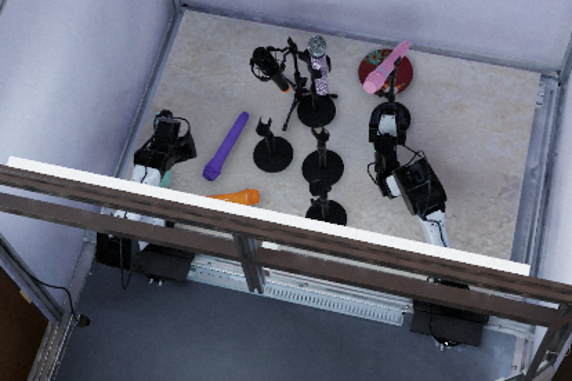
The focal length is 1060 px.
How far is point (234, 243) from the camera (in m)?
2.022
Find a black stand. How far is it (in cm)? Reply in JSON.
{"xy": [321, 167], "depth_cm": 298.5}
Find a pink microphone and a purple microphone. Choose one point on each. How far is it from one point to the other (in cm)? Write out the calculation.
Pink microphone: pixel (380, 72), depth ≈ 270.1 cm
Purple microphone: pixel (213, 169), depth ≈ 297.0 cm
Gap across the image ≈ 52.4 cm
Depth gap = 297.0 - 270.1 = 26.9 cm
Total distance = sqrt(gap across the image^2 + depth gap^2) = sqrt(52.4^2 + 26.9^2) = 58.9 cm
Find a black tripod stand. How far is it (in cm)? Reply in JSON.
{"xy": [300, 82], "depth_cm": 307.0}
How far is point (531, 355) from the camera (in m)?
2.742
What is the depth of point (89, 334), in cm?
280.3
